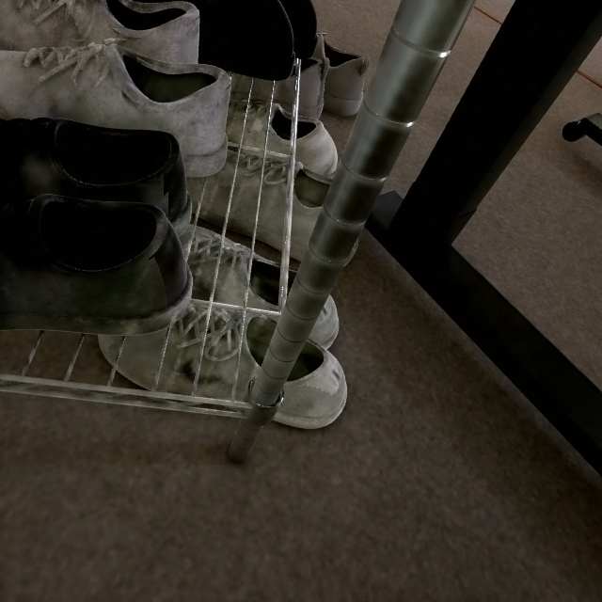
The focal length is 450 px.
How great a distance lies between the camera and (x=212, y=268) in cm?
52.6

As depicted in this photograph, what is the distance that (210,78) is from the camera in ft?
1.52

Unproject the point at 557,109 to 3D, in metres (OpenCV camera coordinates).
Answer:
(0.700, -0.523, 1.232)

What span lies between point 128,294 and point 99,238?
0.08 meters

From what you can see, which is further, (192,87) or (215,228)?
(215,228)

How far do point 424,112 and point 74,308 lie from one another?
0.94 meters

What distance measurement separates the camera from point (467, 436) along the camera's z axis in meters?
0.56

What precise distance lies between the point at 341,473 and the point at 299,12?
62.9 centimetres

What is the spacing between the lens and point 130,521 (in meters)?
0.42

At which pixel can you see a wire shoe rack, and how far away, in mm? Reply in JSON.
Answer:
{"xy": [373, 133], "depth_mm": 164}

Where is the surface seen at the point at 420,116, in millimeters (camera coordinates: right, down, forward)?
(270, -417, 1018)

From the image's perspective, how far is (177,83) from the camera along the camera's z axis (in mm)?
479

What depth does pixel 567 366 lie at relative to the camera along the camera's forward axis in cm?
58.6

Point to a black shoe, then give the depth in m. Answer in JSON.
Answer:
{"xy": [122, 247], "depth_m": 0.372}

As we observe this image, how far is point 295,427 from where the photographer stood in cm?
51.0

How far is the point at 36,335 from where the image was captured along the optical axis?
0.50m

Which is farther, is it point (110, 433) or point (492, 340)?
point (492, 340)

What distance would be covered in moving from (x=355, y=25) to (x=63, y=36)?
966 millimetres

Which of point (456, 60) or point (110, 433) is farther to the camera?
point (456, 60)
